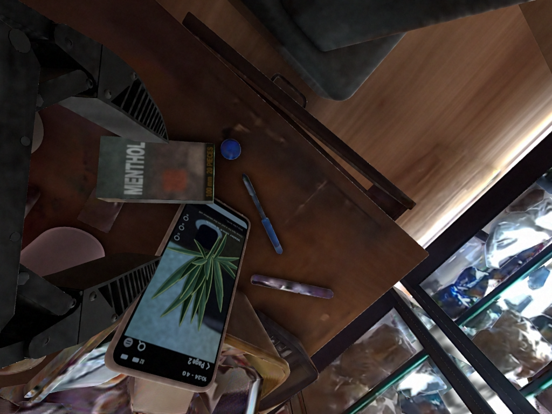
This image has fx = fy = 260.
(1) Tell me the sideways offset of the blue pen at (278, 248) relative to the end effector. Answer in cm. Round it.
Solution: Right: 7 cm
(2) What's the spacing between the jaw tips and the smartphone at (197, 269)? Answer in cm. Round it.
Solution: 8 cm
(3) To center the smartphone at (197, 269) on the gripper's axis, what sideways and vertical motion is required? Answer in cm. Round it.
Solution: Right: 1 cm, then down: 6 cm
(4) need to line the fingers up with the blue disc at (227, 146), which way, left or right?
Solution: Right
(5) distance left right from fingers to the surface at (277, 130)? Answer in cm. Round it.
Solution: Right: 8 cm
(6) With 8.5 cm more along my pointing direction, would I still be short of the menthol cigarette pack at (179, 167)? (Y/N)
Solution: N
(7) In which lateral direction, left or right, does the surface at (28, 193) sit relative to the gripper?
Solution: Left
